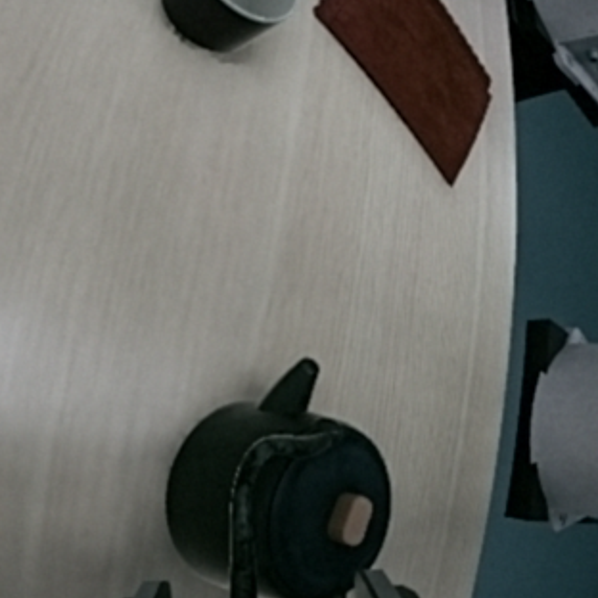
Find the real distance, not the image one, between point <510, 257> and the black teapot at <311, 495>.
13.1 inches
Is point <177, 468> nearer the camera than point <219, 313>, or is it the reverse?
Point <177, 468>
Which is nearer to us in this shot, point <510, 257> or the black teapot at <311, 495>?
The black teapot at <311, 495>
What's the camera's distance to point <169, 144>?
10.4 inches
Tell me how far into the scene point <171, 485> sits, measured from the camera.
9.2 inches
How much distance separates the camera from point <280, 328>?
11.6 inches
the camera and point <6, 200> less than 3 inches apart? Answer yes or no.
No
